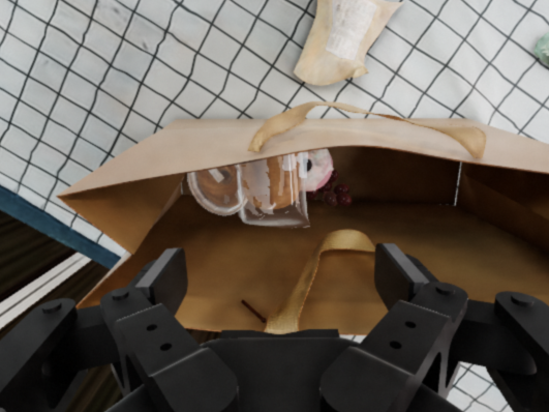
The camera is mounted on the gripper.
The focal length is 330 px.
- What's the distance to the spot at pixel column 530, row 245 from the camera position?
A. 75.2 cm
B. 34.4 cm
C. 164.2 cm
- B
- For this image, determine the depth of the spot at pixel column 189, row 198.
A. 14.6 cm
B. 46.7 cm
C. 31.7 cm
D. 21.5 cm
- B
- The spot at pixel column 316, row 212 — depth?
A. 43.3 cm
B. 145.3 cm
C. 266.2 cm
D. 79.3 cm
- A
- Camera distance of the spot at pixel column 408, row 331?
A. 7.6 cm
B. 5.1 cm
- A
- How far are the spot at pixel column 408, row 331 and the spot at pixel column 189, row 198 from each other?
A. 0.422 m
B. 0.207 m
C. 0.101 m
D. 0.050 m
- A
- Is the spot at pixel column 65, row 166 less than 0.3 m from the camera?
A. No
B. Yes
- A
